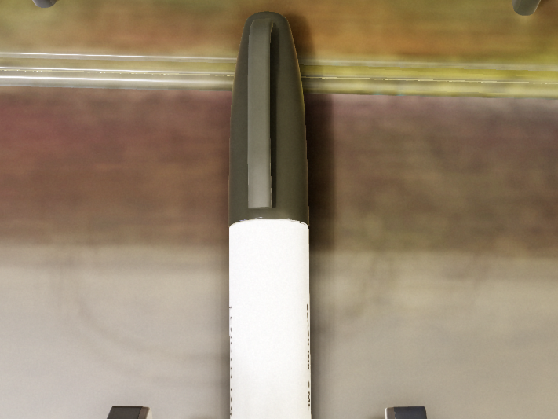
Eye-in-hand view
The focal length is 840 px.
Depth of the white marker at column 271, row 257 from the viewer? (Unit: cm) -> 18.2 centimeters
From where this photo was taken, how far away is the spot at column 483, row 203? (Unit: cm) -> 20.2 centimeters
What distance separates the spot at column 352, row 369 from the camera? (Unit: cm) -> 19.4 centimeters
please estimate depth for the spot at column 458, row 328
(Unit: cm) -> 19.5 centimeters
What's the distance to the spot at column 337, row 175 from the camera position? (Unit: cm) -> 20.7 centimeters
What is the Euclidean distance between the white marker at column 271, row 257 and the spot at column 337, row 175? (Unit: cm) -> 3.5 centimeters
